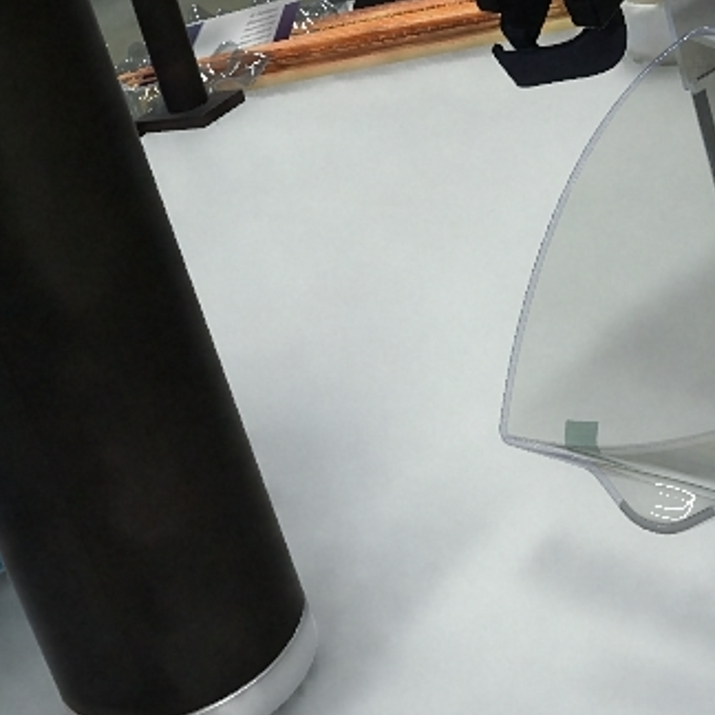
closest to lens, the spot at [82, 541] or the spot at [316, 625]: The spot at [82, 541]
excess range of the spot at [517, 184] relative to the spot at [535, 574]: 258 mm
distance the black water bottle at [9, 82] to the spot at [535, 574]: 204 mm
